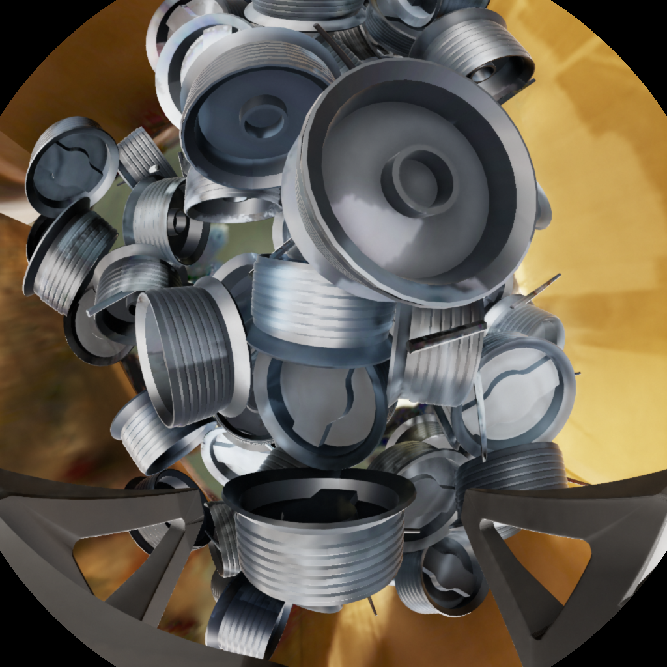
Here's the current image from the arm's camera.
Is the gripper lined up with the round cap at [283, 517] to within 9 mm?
no
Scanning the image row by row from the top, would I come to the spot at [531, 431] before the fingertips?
Yes.
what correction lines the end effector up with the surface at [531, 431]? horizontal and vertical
That's 121 mm to the right and 8 mm up.
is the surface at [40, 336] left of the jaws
yes
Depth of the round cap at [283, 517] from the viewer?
Close to 88 mm.
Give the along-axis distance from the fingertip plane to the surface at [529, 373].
About 37 mm, forward only.
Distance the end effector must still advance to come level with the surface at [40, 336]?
Around 50 mm forward.
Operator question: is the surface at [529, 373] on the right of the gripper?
yes
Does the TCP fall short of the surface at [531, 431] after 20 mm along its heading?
yes
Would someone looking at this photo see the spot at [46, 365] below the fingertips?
No.
